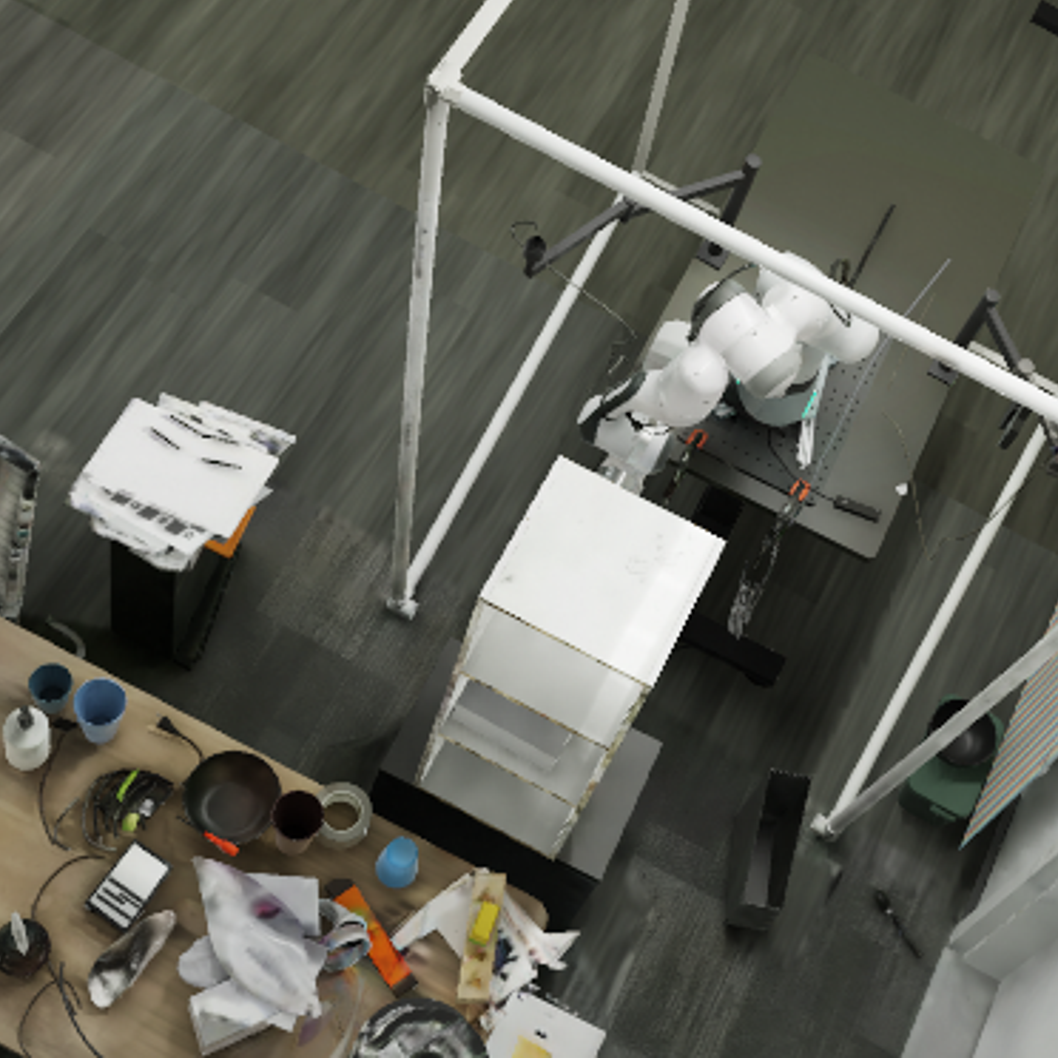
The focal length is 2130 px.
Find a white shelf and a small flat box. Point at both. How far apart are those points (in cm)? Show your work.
White shelf: at (561, 595), depth ≈ 343.0 cm
Small flat box: at (143, 883), depth ≈ 368.3 cm
Offset across the image ≈ 90.9 cm
Depth offset = 368.3 − 343.0 = 25.3 cm
Straight-line distance = √(offset across the image² + depth offset²) = √(90.9² + 25.3²) = 94.4 cm
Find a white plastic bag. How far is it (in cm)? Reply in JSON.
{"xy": [268, 945], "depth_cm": 361.1}
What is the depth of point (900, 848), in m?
4.838
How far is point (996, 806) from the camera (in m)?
4.578
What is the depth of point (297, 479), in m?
4.955
